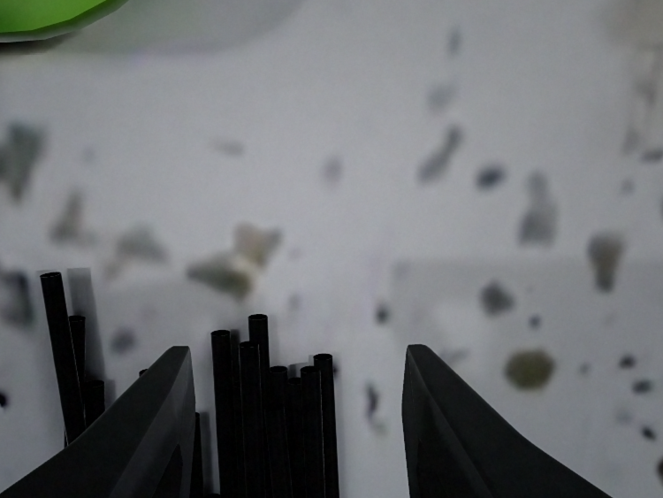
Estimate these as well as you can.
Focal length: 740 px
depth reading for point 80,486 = 7.1 cm
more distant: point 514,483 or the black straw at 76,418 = the black straw at 76,418
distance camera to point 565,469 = 7.6 cm
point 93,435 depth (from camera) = 8.1 cm
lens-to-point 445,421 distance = 8.8 cm
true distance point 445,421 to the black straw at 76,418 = 11.6 cm
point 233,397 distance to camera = 18.2 cm
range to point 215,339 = 17.8 cm
